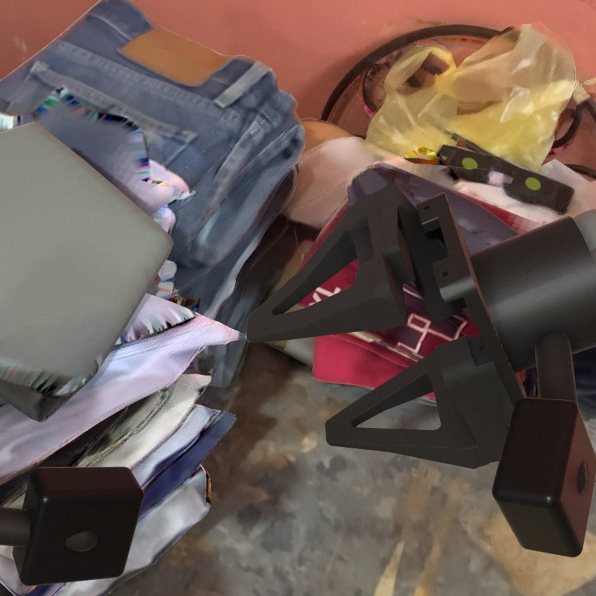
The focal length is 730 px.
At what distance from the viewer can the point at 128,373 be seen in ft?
1.31

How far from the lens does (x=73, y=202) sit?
445 millimetres

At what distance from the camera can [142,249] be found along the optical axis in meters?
0.41

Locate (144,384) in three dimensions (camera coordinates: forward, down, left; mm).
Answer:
(404, 48, 85)

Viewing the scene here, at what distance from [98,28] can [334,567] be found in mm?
503

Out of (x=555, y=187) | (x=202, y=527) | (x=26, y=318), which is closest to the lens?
(x=26, y=318)

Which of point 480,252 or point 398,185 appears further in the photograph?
point 398,185

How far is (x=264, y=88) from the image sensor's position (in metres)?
0.62

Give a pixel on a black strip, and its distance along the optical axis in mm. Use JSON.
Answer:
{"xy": [512, 174], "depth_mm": 769}

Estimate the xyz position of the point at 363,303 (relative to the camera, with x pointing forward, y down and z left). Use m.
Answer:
(0.278, 0.002, -0.025)

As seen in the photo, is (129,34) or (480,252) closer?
(480,252)

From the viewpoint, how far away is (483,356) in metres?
0.30

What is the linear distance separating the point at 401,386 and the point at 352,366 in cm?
24.4

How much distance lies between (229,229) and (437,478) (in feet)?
0.86

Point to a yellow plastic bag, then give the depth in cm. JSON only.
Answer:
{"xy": [426, 90], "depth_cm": 80.8}

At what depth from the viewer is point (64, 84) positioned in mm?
614

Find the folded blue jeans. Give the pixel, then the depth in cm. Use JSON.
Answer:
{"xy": [184, 213], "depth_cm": 55.8}

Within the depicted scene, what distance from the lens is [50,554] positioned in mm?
279

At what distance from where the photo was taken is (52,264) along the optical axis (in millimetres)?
415

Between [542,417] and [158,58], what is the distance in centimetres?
50.2
